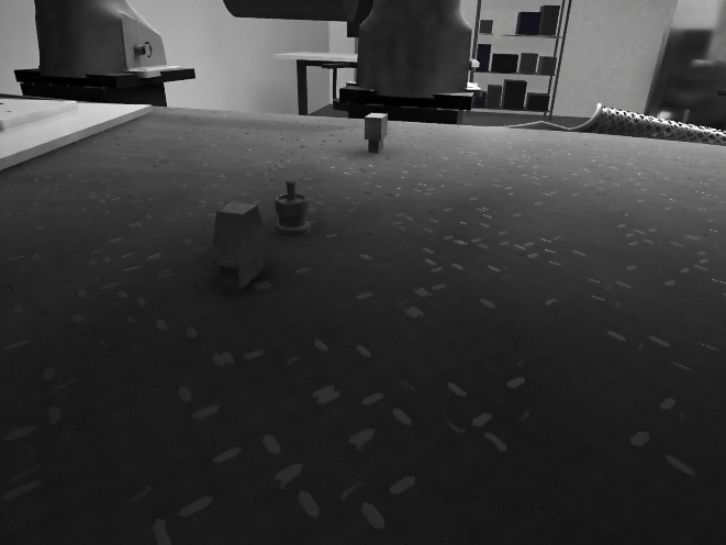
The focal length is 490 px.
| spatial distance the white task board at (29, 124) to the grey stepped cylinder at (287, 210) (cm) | 30.8 |
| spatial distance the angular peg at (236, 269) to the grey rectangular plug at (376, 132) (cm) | 21.6 |
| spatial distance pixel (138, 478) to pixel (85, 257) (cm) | 11.9 |
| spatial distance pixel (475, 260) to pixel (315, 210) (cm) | 8.7 |
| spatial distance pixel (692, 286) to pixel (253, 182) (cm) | 21.8 |
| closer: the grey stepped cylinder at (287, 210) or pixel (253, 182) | grey stepped cylinder at (287, 210) |
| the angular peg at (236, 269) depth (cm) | 15.8 |
